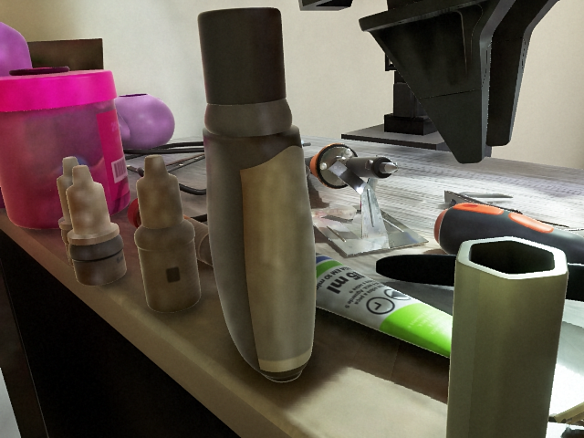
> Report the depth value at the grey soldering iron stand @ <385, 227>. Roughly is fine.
31 cm
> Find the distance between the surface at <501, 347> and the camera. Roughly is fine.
10 cm
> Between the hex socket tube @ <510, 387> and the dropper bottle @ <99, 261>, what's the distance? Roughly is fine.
21 cm
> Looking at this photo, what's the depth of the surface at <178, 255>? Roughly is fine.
22 cm
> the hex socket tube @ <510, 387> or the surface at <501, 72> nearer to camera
The hex socket tube @ <510, 387>
